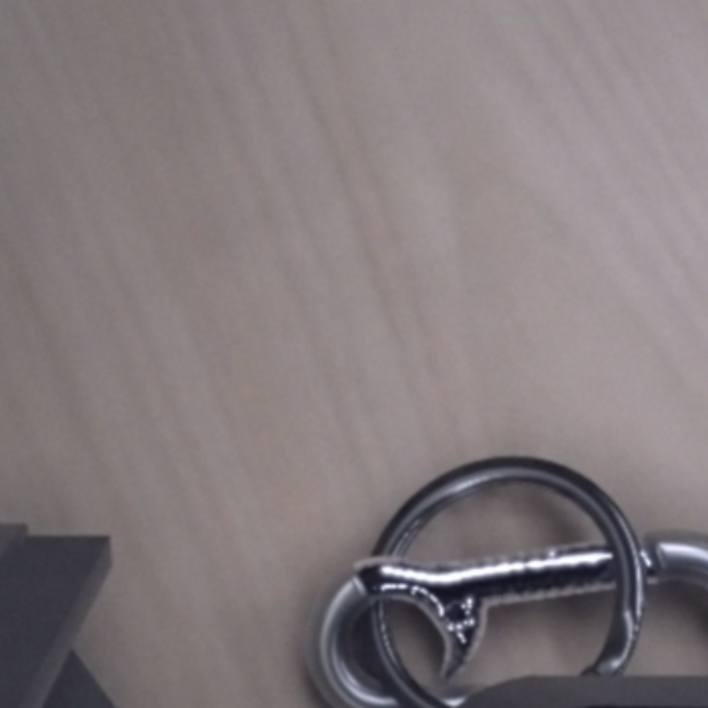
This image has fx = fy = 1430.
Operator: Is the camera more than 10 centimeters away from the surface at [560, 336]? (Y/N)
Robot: Y
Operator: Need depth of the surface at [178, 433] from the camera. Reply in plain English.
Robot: From the lens, the surface at [178, 433] is about 16 centimeters away.
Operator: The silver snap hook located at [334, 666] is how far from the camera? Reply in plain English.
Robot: The silver snap hook located at [334, 666] appears at a camera distance of 14 centimeters.
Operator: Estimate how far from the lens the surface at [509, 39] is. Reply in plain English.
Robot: The estimated depth of the surface at [509, 39] from the camera is 16 centimeters.
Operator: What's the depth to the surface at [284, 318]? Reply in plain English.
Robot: From the lens, the surface at [284, 318] is about 16 centimeters away.
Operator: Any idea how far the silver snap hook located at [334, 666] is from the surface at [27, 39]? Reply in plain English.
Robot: distance from the silver snap hook located at [334, 666] to the surface at [27, 39] is roughly 8 centimeters
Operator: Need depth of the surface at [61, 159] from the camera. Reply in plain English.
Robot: The distance from the camera to the surface at [61, 159] is 16 centimeters.
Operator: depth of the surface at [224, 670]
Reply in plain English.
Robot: Judging by eye, the surface at [224, 670] is 15 centimeters from the camera.
